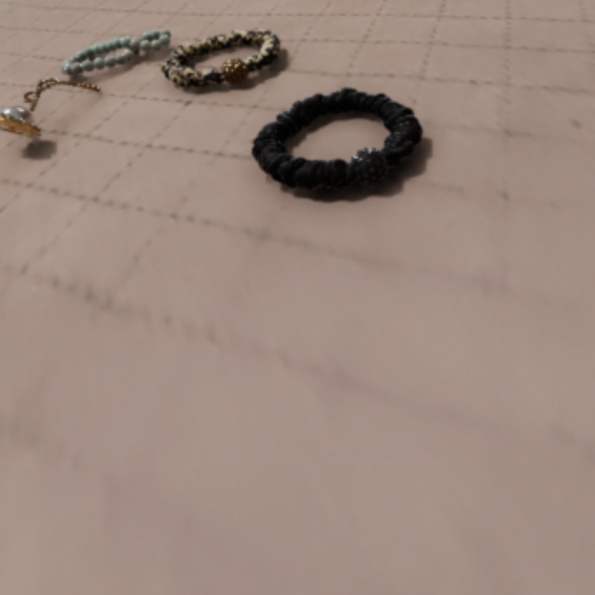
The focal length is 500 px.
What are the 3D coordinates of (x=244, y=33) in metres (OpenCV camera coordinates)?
(-0.029, -0.141, 0.239)

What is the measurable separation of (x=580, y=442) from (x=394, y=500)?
38 millimetres

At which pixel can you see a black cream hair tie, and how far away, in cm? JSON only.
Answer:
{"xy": [260, 37], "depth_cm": 22.9}

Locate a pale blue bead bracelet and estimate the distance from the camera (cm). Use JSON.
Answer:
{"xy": [87, 65], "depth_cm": 24.3}

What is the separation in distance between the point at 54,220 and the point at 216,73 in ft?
0.311

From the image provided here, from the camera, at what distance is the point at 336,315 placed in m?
0.130

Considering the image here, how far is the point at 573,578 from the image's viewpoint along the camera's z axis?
0.094 meters

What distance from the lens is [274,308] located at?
134mm

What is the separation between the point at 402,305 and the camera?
0.420 ft

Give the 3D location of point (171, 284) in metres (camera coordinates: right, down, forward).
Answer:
(-0.035, -0.006, 0.146)

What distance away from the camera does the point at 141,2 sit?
314 millimetres

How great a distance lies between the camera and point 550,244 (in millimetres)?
131

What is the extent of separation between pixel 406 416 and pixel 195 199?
9.8 centimetres

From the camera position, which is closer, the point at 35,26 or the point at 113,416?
the point at 113,416

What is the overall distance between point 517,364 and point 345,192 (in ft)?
0.236

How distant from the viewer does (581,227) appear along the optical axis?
132 millimetres

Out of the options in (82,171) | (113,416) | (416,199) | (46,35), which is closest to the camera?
(113,416)

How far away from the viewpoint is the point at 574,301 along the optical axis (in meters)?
0.121

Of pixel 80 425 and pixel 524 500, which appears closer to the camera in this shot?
pixel 524 500
